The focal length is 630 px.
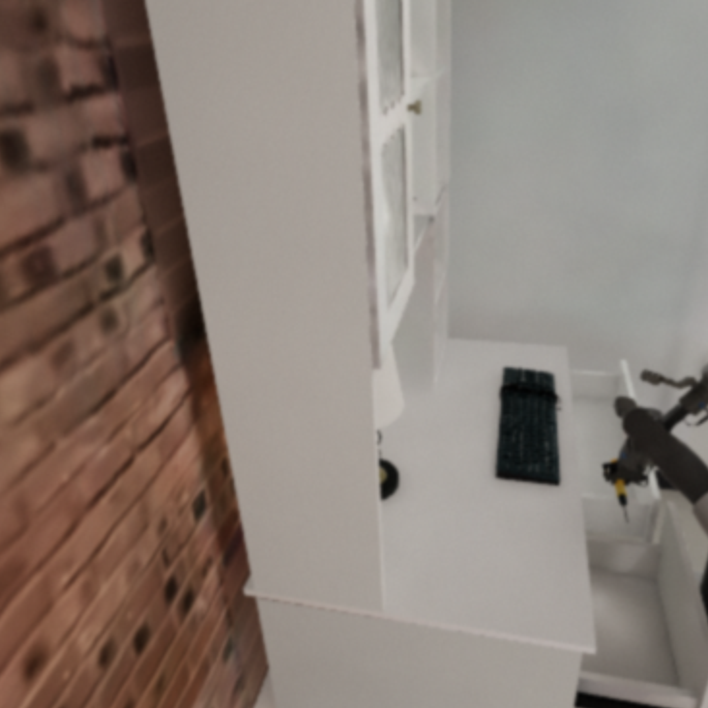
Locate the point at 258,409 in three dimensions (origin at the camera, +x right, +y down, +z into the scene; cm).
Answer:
(-14.9, 8.4, 98.9)

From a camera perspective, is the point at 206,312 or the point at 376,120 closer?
the point at 376,120

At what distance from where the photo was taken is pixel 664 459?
108.6 cm

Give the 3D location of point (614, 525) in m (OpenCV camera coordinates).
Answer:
(0.603, 0.394, 1.468)

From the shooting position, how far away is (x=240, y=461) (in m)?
1.054

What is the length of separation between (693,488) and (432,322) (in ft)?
2.492

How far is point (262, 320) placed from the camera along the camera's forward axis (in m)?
0.903

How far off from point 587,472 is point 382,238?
3.574ft

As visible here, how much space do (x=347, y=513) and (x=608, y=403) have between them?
45.54 inches

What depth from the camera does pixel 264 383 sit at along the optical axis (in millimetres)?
961

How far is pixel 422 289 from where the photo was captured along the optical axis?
159.6cm

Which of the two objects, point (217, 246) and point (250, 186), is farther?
point (217, 246)

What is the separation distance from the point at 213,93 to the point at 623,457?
100.1 centimetres

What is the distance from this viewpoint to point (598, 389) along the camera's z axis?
190.1 cm

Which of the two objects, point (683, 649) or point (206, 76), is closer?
point (206, 76)

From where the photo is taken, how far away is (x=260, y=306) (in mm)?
892

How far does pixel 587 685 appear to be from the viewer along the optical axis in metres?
1.166
